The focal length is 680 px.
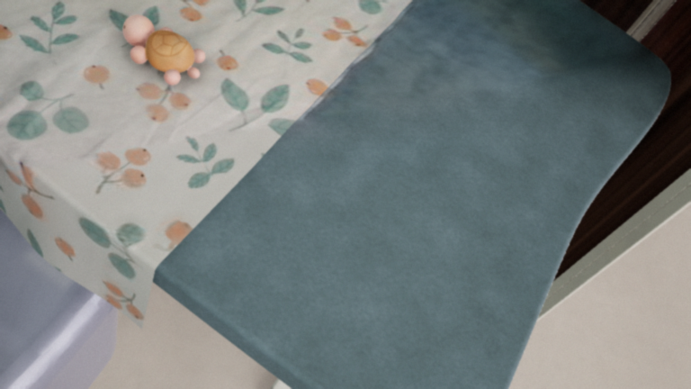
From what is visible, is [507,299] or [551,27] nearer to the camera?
[507,299]

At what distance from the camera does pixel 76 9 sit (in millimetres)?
707

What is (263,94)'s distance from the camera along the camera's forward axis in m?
0.72

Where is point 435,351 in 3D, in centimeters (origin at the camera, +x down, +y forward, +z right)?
(14.1, 61.3, 8.1)

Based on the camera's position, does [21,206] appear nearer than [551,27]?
Yes

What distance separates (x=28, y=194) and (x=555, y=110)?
0.60 m

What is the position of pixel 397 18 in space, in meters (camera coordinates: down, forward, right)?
(-0.220, 0.850, 0.065)

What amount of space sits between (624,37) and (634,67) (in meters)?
0.06

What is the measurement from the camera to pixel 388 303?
62.6cm

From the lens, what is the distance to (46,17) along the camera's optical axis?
690mm

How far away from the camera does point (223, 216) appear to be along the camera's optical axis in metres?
0.63

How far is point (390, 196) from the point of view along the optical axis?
694 millimetres

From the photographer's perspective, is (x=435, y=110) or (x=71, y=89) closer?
(x=71, y=89)

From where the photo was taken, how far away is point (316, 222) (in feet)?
2.14

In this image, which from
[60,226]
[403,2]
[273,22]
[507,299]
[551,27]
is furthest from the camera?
[551,27]

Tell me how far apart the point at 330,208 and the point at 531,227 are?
222 millimetres

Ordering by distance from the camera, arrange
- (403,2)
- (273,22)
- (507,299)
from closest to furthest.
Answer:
1. (507,299)
2. (273,22)
3. (403,2)

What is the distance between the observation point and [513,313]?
2.164 ft

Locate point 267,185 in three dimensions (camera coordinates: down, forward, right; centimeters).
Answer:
(-0.9, 65.9, -7.5)

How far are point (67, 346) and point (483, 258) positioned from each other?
0.53 meters

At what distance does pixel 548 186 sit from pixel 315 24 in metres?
0.33

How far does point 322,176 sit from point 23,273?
44.0 cm

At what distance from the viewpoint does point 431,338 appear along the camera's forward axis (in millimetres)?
619
